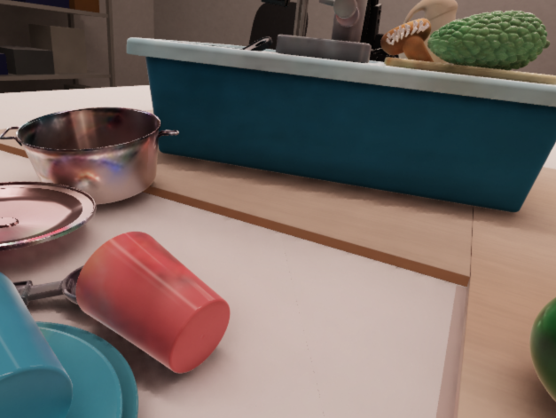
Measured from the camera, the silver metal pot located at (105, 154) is 27.7 centimeters away.
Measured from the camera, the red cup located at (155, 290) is 15.6 centimeters away.
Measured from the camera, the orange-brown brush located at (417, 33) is 33.9 centimeters away.
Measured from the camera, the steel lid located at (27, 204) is 26.6 centimeters away.
